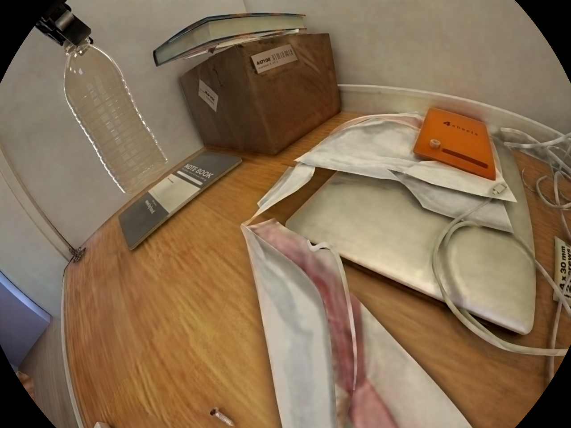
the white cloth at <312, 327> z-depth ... 9.0 centimeters
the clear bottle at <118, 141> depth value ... 15.5 centimeters
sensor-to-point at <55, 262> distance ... 22.7 centimeters
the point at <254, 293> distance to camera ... 15.3 centimeters
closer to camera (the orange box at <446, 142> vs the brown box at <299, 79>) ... The orange box
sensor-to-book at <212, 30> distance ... 17.7 centimeters
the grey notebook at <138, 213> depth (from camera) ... 28.0 centimeters
